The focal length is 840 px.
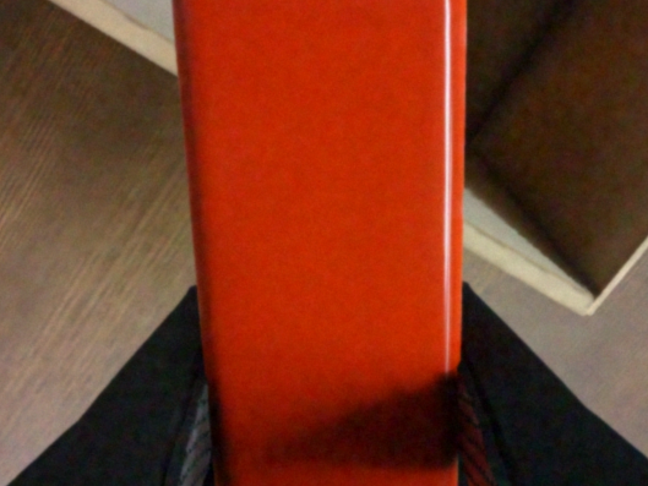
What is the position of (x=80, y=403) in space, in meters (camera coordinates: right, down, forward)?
(-0.079, 0.052, 0.275)

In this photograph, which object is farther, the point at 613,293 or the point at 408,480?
the point at 613,293

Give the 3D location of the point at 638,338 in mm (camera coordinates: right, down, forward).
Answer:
(108, 33, 284)

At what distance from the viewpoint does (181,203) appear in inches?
9.90

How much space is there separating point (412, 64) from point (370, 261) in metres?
0.016

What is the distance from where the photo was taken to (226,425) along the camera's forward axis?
0.232 feet

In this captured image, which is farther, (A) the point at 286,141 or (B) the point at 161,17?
(B) the point at 161,17

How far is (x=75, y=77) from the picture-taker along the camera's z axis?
23.5 centimetres

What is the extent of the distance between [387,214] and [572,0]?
19.0 centimetres

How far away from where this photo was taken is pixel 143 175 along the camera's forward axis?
0.811ft

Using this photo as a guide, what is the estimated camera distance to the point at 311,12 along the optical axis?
0.208 ft

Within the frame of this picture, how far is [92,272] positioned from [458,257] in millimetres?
206

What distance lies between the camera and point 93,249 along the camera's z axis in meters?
0.255

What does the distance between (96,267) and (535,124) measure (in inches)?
5.38

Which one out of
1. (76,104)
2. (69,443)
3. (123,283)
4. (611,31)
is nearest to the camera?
(69,443)

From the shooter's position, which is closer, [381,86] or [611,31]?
[381,86]

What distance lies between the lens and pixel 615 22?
0.204 m

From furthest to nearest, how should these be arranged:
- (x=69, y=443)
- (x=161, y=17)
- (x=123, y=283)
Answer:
(x=123, y=283) → (x=161, y=17) → (x=69, y=443)

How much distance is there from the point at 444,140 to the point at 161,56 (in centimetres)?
8.1

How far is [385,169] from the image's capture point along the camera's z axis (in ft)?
0.216

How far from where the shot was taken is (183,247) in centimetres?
25.7

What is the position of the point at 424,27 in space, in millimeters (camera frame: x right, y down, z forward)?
(8, -16, 64)
